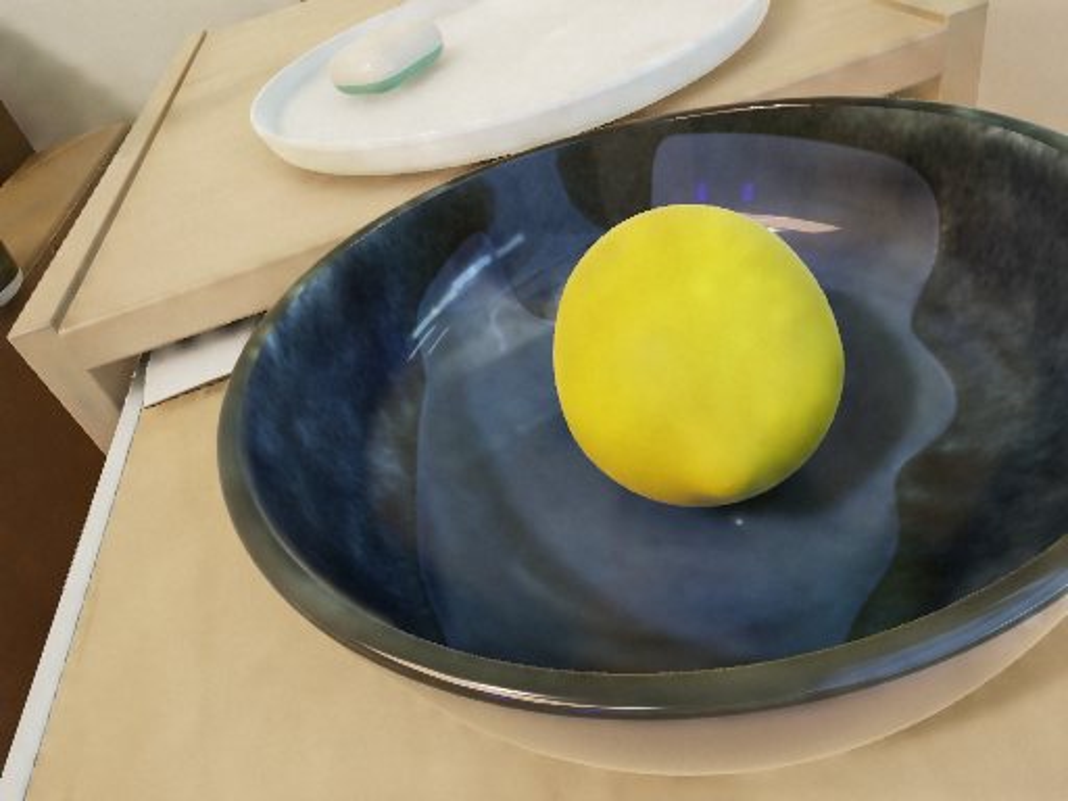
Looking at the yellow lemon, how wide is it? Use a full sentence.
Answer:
To grasp the yellow lemon, the gripper must open about 5.6 cm.
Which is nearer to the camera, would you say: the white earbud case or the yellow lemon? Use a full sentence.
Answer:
Comparing the white earbud case with the yellow lemon, the nearer to the camera is the yellow lemon.
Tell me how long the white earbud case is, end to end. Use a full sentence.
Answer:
From one end to the other, the white earbud case is roughly 6.2 cm.
